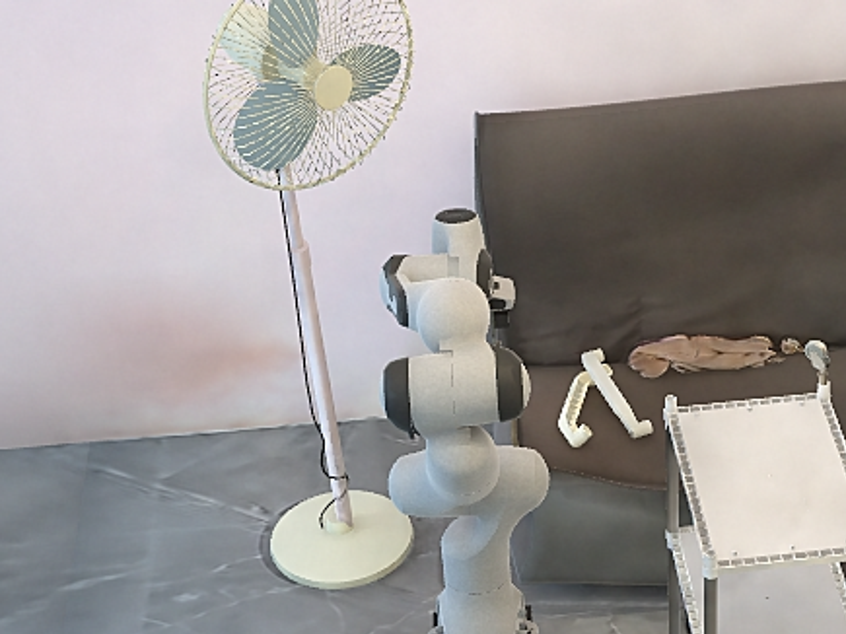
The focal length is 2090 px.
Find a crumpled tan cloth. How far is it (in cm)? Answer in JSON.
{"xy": [652, 358], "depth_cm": 438.3}
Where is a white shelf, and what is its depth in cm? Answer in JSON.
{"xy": [788, 504], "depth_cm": 352.1}
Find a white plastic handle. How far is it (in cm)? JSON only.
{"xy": [592, 362], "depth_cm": 426.3}
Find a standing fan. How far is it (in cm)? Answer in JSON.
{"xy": [281, 102], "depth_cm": 365.0}
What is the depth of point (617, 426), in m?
4.18
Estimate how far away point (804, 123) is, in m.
4.25
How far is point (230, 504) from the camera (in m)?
4.55
